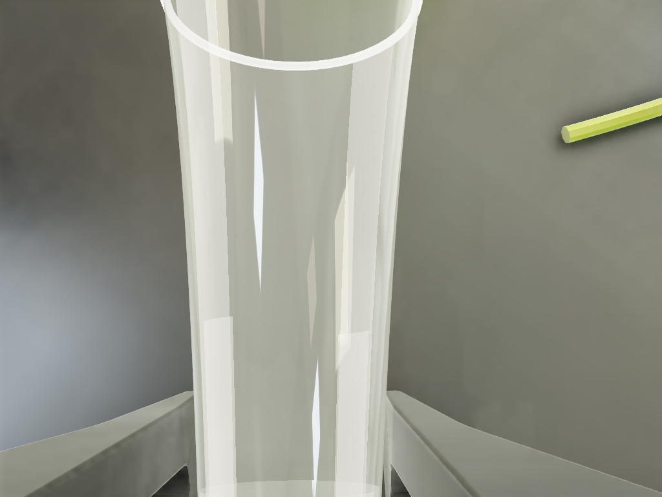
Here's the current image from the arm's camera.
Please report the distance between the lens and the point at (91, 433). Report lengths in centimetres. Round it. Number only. 9
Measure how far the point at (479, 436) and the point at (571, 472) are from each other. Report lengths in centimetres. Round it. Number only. 2
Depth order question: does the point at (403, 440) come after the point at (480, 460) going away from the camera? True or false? True
